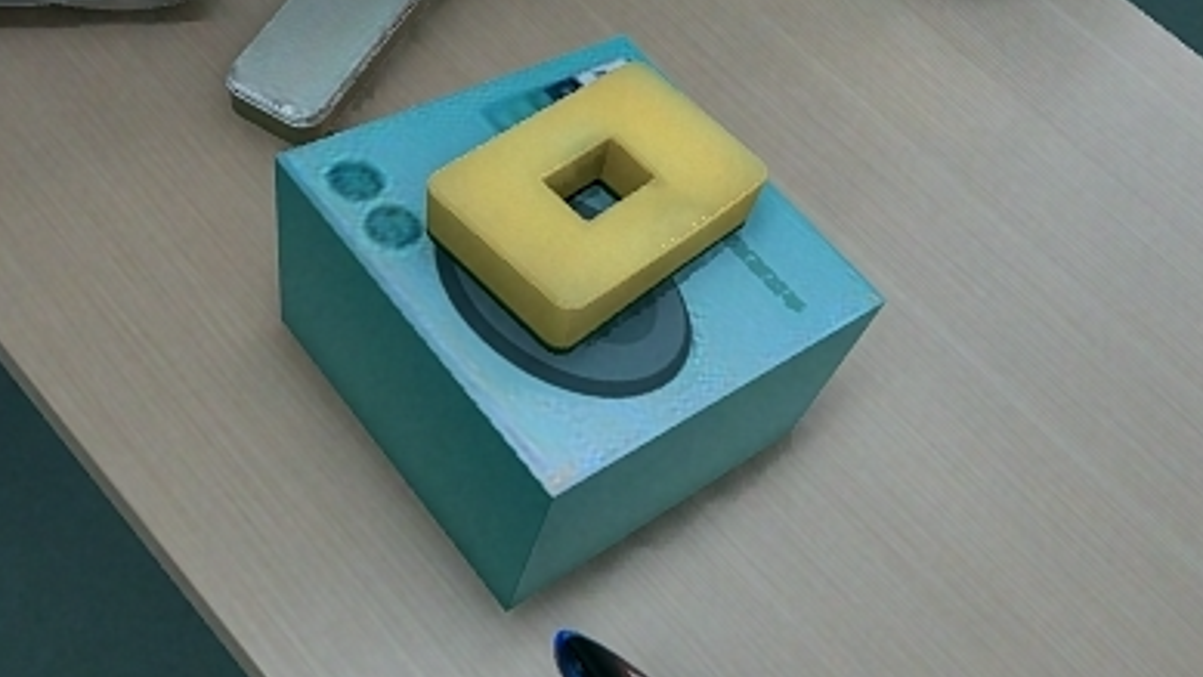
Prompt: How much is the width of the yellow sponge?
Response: I'd say 7 centimetres.

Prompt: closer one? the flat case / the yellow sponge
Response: the yellow sponge

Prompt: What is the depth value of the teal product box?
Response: Depth: 33 centimetres.

